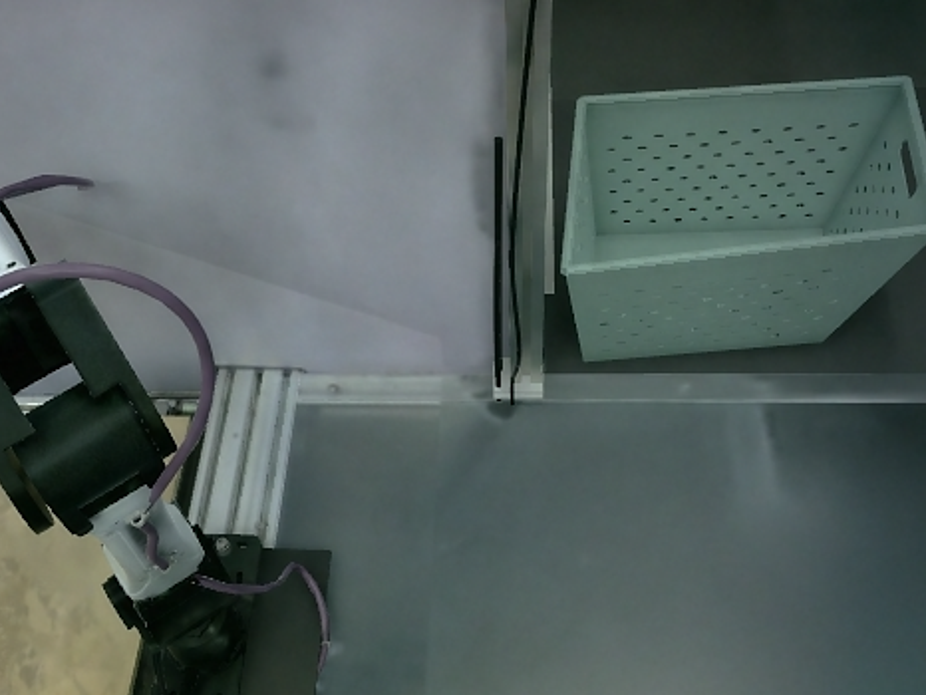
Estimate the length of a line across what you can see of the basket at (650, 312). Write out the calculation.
Real size ≈ 25.5 cm
Edges: (743, 85), (760, 347)
Size in pixels = sqrt((760 - 743)^2 + (347 - 85)^2) = 263 px
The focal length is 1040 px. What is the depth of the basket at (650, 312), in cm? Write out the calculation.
Distance = focal length * real size / size in pixels = 1040 * 25.5 / 263 = 100.8 cm
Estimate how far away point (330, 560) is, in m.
0.94
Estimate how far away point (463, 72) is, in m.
0.76
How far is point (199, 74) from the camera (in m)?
0.79
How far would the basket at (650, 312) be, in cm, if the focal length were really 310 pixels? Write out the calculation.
Distance = focal length * real size / size in pixels = 310 * 25.5 / 263 = 30.1 cm
